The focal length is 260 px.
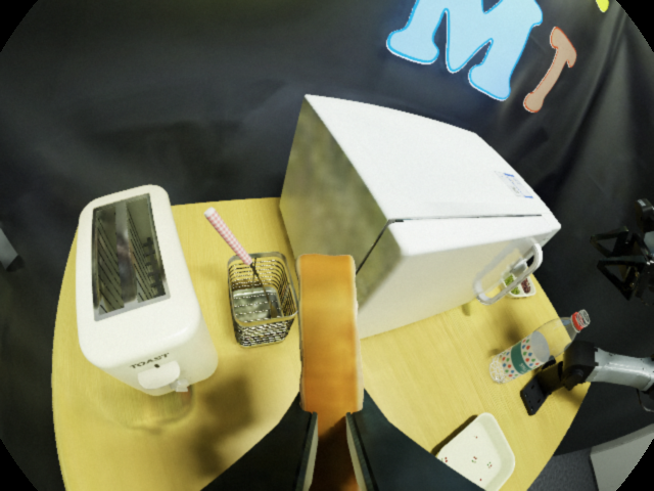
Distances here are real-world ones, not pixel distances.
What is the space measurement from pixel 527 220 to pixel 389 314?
24.4 cm

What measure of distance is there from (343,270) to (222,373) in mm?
330

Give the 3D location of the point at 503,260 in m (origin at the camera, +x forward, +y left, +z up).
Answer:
(0.317, -0.253, -0.021)

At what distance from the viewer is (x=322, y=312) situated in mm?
66

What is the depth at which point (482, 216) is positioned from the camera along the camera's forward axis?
0.26m

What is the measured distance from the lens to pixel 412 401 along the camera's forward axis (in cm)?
34.6

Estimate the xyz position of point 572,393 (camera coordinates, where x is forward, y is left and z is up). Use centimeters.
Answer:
(39.8, -66.3, -39.9)

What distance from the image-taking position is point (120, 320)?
168mm

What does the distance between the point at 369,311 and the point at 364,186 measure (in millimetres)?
131

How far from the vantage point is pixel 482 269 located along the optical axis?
30.8 centimetres

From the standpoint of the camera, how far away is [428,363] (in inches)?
15.63

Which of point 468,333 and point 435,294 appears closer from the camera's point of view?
point 435,294

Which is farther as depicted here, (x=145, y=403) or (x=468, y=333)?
(x=468, y=333)

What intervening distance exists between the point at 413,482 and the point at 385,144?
310 millimetres

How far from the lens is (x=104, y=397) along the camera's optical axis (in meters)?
0.22

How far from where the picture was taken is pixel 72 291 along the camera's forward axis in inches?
11.50

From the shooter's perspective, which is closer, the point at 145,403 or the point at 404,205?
the point at 404,205

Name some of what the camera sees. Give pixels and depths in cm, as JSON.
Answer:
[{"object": "clear plastic bottle", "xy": [549, 340], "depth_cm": 28.9}, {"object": "white toaster", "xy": [114, 281], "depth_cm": 24.7}, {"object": "microwave oven", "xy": [434, 194], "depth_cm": 24.5}, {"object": "pink checkered stick", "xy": [208, 214], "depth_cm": 26.7}, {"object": "silver wire basket", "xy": [250, 312], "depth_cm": 36.7}]
